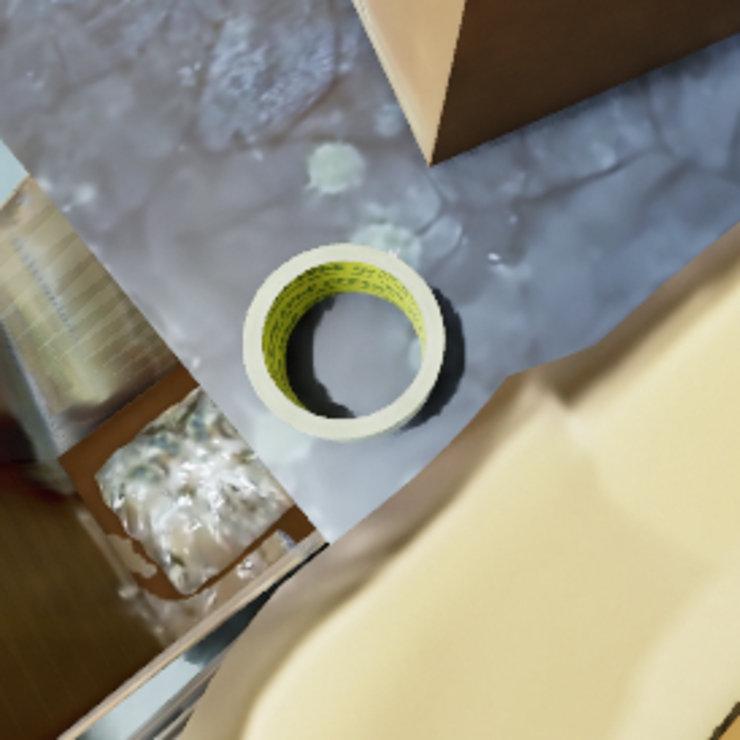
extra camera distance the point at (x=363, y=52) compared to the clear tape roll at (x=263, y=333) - 7.4 cm
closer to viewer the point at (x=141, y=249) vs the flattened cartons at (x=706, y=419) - the flattened cartons at (x=706, y=419)
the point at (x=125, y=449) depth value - 106.4 cm
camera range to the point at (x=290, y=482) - 28.7 cm
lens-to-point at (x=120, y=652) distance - 89.8 cm
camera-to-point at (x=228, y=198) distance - 31.6 cm
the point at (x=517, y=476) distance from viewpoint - 12.2 cm
